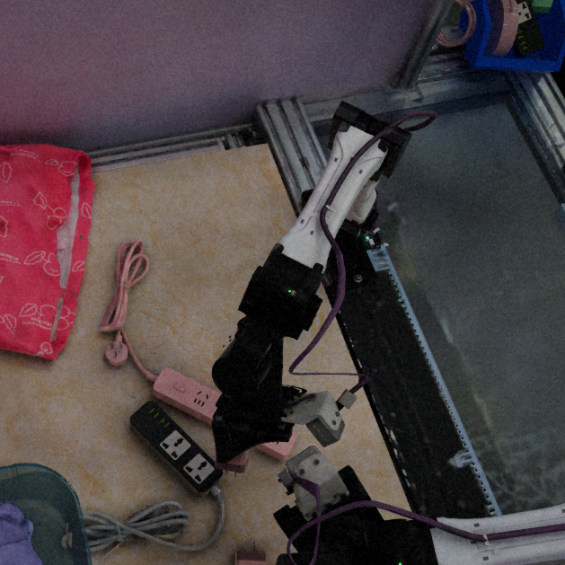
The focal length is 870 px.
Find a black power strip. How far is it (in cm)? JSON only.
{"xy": [200, 476], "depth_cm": 127.1}
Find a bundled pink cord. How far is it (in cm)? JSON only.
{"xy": [122, 274], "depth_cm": 140.0}
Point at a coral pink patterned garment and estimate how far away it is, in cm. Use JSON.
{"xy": [13, 291], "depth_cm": 135.7}
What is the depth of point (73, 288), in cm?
140.9
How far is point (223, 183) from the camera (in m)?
1.535
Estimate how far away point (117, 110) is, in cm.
151.2
